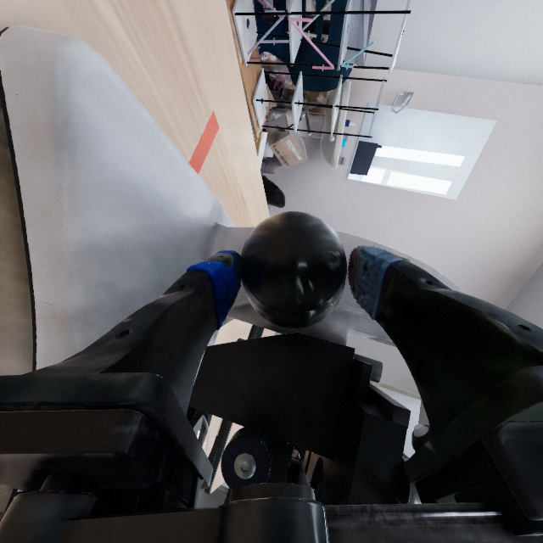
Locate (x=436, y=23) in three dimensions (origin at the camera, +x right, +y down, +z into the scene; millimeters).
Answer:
(854, -1285, 1258)

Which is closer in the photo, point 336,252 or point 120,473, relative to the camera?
point 120,473

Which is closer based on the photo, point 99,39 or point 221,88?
point 99,39

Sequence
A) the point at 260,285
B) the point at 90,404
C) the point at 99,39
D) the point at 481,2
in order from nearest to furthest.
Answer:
the point at 90,404
the point at 260,285
the point at 99,39
the point at 481,2

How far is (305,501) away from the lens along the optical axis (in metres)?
0.027

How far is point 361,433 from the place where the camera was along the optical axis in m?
0.097

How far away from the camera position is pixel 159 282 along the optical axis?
5.51 inches

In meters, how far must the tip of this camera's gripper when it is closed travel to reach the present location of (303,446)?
0.105

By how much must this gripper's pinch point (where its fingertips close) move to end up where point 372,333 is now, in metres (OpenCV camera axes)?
(0.052, 0.048, 0.030)

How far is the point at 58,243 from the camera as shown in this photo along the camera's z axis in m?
0.102

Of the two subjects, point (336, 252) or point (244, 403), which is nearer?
point (336, 252)

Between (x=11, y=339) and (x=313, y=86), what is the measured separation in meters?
1.274

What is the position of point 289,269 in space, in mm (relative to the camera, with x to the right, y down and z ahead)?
(7, -1, 89)

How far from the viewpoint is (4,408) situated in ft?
0.129

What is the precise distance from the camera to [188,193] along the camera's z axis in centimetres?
14.3

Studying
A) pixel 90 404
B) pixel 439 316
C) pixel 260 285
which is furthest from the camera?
pixel 260 285

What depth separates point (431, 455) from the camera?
6.4 cm

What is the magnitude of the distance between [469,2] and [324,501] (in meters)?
1.839

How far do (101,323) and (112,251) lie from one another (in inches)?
1.49

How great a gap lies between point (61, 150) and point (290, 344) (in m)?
0.137

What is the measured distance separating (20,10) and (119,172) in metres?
0.067

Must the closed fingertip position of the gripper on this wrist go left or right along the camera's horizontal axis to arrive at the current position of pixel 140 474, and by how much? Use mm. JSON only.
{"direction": "left", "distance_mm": 32}

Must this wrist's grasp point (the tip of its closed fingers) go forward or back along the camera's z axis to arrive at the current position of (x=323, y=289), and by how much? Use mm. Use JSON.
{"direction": "back", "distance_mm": 25}

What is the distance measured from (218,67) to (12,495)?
33.8 cm

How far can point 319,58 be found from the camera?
959 mm

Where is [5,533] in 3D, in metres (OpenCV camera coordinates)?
(-0.035, 0.034, 0.032)

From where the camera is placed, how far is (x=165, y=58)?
0.167 m
